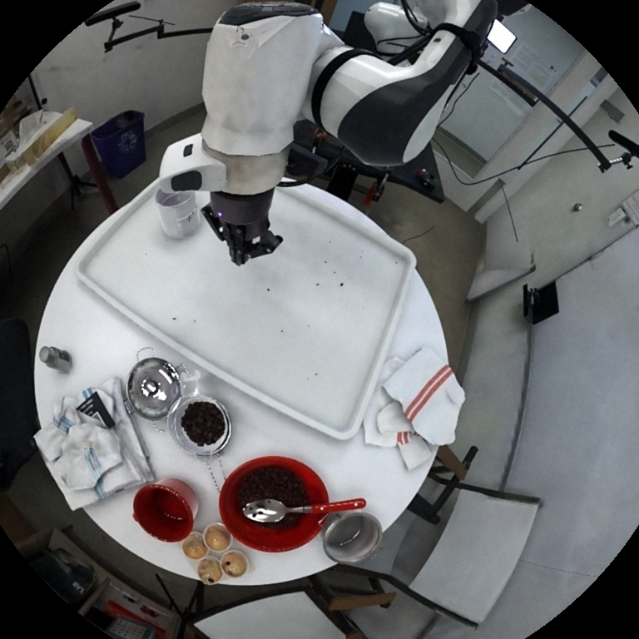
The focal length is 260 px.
Relative to the camera, the surface at (350, 395) sits at a depth of 451 mm.
The spoon near (274, 507) lies at a distance from the red mug near (161, 505) of about 191 mm.
Between the spoon near (274, 507) and the chair near (489, 544), the object deeper in the scene is the chair.
